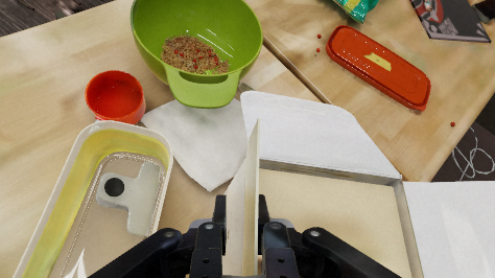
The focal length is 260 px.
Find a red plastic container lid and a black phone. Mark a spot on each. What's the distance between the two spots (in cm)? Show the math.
Red plastic container lid: at (408, 89), depth ≈ 53.8 cm
Black phone: at (484, 13), depth ≈ 74.8 cm
Gap across the image ≈ 44.7 cm
Depth gap = 74.8 - 53.8 = 21.0 cm
Total distance = sqrt(gap across the image^2 + depth gap^2) = sqrt(44.7^2 + 21.0^2) = 49.4 cm
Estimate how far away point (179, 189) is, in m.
0.361
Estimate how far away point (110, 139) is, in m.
0.328
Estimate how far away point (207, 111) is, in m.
0.417
